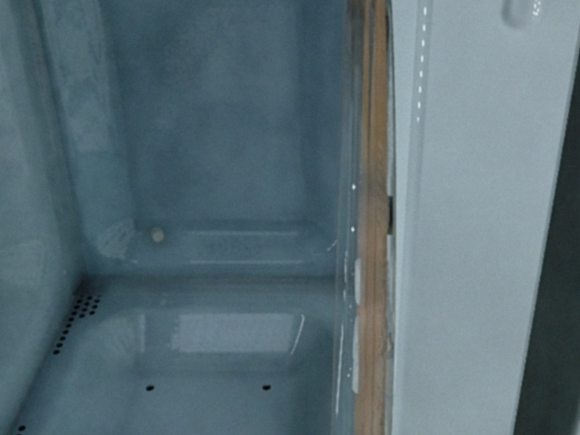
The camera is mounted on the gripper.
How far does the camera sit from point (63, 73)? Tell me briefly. 16.6 inches or so.
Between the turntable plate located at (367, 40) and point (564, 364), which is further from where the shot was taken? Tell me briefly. My answer is point (564, 364).
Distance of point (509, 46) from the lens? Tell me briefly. Its depth is about 5.0 inches.
